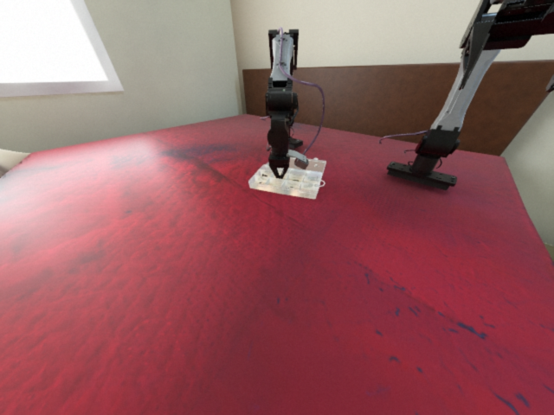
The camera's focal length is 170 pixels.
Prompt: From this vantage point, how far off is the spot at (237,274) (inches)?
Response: 13.9 inches.

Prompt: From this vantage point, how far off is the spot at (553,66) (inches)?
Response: 25.7 inches.

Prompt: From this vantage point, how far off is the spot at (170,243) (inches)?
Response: 16.5 inches.

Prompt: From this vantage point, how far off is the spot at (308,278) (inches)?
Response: 13.5 inches.

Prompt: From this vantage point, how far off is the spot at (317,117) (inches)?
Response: 52.4 inches.

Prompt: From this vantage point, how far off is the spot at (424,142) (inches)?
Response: 21.3 inches.

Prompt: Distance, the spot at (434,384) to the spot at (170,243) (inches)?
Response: 20.2 inches.

